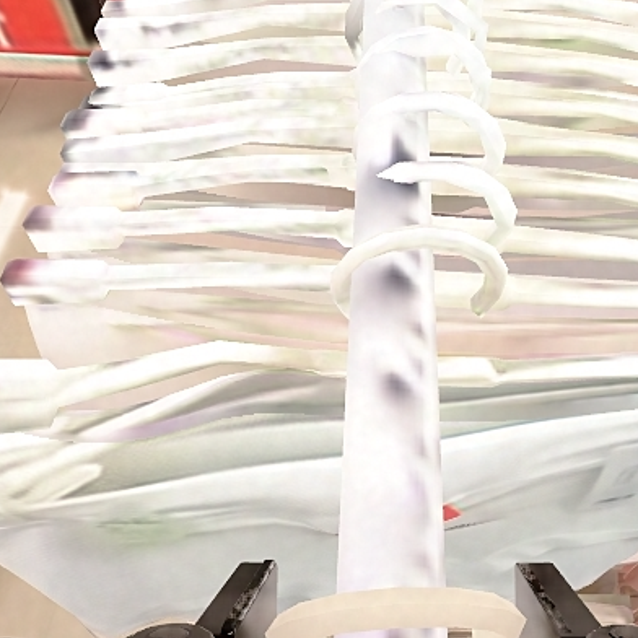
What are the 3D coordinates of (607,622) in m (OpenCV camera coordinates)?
(0.189, 0.198, 0.462)

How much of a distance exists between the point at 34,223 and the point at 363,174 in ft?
0.432

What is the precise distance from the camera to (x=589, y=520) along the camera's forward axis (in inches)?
11.70

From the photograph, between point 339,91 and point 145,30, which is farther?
point 145,30

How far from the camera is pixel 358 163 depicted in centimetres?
18.2

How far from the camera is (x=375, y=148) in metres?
0.178

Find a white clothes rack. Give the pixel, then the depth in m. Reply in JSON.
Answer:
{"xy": [399, 544], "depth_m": 0.124}

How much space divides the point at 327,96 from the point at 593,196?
0.347ft

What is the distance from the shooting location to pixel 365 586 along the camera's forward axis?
0.122 metres

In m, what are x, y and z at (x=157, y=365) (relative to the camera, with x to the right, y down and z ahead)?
(-0.046, 0.013, 0.211)

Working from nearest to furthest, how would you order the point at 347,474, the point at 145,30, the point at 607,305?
the point at 347,474
the point at 607,305
the point at 145,30

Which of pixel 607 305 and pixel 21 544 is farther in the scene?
pixel 21 544

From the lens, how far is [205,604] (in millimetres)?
329

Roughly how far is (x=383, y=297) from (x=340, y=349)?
9.7cm

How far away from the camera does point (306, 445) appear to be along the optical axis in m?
0.231

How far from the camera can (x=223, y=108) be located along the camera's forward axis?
27.7 cm

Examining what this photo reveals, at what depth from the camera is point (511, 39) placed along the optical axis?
0.320 metres

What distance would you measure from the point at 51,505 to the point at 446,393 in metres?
0.124
